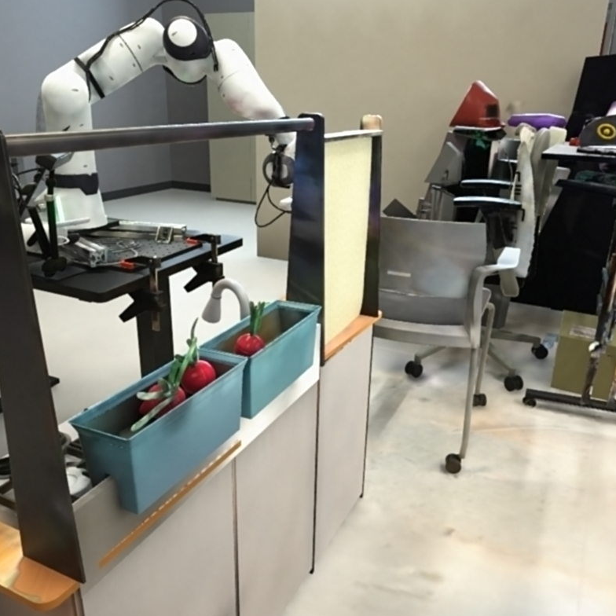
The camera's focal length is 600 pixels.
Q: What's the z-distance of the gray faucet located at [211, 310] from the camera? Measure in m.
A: 1.16 m
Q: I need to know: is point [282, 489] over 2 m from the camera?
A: no
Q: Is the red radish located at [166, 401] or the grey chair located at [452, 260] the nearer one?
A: the red radish
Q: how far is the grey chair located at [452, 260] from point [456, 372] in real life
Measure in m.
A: 0.96 m
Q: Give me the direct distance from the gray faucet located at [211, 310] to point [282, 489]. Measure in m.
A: 0.39 m
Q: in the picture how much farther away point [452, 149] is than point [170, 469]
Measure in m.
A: 2.32 m
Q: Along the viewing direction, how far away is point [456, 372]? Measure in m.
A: 2.59 m
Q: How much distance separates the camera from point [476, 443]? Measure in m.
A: 2.06 m
